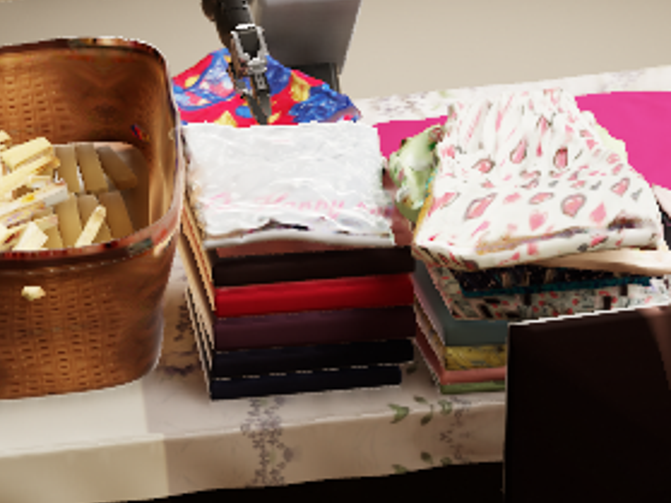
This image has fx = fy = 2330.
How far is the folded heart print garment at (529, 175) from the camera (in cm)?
269.7
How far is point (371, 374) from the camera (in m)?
2.787
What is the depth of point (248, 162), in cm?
283.0
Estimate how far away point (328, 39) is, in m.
3.786
